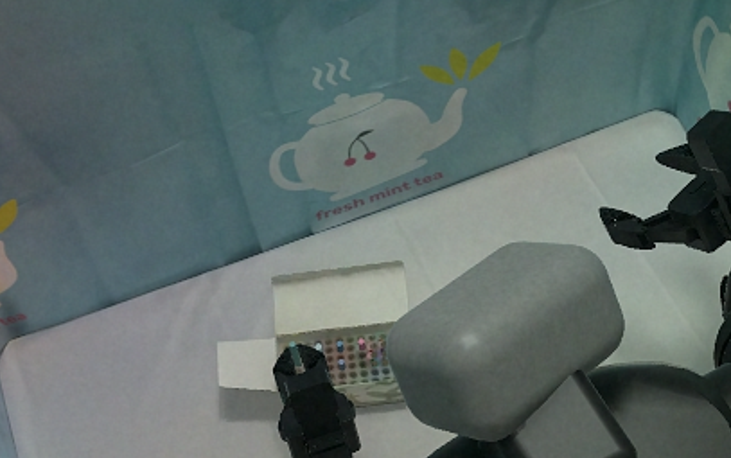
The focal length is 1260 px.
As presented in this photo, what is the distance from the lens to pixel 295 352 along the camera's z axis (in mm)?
1550

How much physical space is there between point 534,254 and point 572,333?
0.218 ft

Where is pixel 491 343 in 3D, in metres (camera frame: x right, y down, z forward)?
(0.082, 0.075, 0.817)

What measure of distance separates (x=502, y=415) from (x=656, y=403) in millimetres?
163

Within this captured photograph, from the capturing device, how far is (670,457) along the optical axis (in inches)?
35.69

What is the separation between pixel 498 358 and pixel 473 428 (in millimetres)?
52

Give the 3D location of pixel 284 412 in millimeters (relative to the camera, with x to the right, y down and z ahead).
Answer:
(-92, 208, 1425)

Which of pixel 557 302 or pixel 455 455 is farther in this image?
pixel 455 455

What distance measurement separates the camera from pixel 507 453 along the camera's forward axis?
839 millimetres

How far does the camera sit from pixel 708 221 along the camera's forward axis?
1311 millimetres

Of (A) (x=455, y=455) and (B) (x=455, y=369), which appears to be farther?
(A) (x=455, y=455)

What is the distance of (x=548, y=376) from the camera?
0.84 metres

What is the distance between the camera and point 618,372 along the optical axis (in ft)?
3.13

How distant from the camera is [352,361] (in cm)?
157.7

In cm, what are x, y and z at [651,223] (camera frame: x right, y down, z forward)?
(30.8, -0.6, 135.7)

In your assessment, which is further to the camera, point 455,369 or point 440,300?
point 440,300

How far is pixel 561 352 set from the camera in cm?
84.8

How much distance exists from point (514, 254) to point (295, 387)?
1.533 ft

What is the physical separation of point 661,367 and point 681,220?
39.4cm

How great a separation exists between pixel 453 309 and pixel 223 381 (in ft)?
2.44

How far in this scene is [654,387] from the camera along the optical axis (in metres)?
0.94
